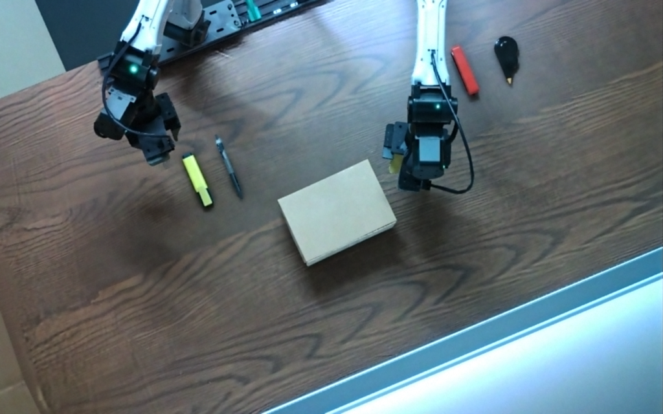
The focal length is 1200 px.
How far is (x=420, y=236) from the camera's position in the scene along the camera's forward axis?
96.34 inches

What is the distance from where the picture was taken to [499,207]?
2.46 meters

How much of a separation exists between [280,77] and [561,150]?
60.2 cm

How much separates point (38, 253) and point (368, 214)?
2.231ft

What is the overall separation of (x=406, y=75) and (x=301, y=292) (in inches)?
19.73

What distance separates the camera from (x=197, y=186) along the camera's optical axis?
2444 millimetres

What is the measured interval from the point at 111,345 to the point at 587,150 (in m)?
1.05

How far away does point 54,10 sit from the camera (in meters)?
3.26

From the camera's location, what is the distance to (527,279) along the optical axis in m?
2.44

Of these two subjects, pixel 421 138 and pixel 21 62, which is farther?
pixel 21 62

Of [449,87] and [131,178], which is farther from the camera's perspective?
[131,178]

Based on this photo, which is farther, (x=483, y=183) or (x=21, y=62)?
(x=21, y=62)

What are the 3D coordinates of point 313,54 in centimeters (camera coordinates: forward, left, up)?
(249.6, 3.7, 32.0)

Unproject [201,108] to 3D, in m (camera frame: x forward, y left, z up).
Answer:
(2.479, 0.269, 0.205)

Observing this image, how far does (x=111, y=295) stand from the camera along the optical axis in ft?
7.96

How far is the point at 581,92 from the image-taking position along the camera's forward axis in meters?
2.49

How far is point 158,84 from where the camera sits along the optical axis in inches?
97.85
